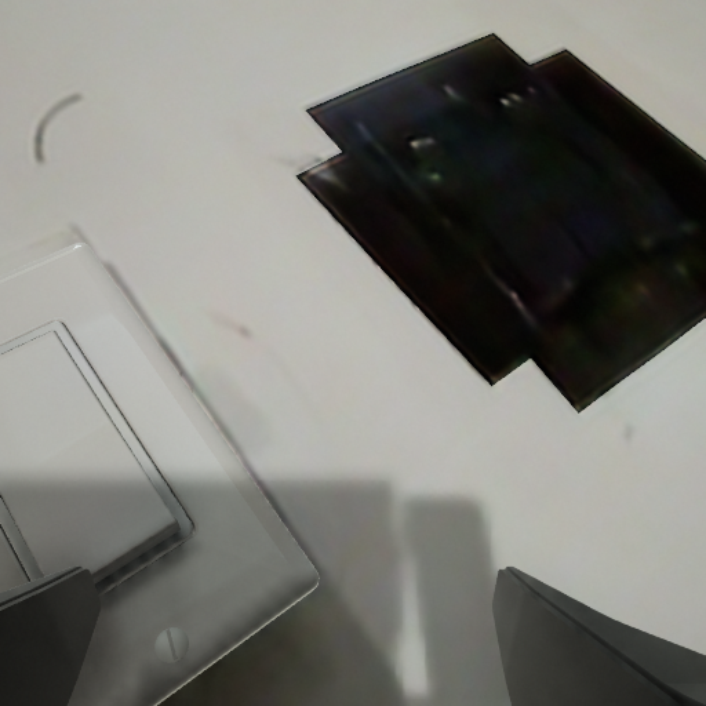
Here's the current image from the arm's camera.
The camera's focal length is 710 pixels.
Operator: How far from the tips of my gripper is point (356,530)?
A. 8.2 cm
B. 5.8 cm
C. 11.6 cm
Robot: B. 5.8 cm
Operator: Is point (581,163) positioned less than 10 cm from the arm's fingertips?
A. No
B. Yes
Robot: A. No
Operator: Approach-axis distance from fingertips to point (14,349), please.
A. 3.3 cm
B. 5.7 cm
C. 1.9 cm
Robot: B. 5.7 cm
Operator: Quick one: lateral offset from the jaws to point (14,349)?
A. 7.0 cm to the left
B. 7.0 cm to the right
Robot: A. 7.0 cm to the left
